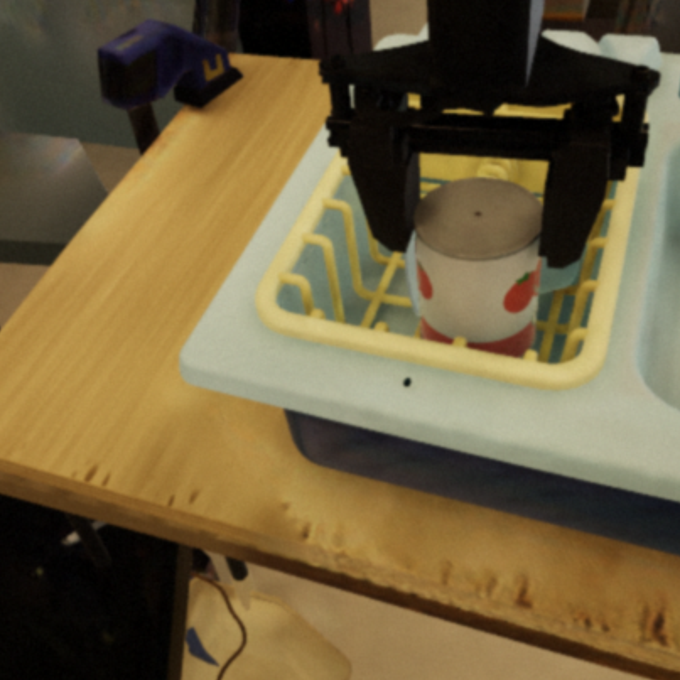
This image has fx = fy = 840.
### Check whether the distance from the camera to the surface at x=625, y=382 exceeds 60 centimeters. (yes/no)
no

### Check whether the distance from the camera to the yellow dish rack at x=439, y=358 exceeds 70 centimeters. (yes/no)
no

### Check whether the distance from the camera to the surface at x=517, y=10 exceeds 40 centimeters. (yes/no)
no

### Check whether the distance from the camera to the surface at x=463, y=483 exceeds 60 centimeters. (yes/no)
no

### Check whether the distance from the camera to the surface at x=512, y=189 exceeds 70 centimeters. (yes/no)
no

### Check whether the distance from the camera to the surface at x=663, y=491 exceeds 10 centimeters. (yes/no)
yes

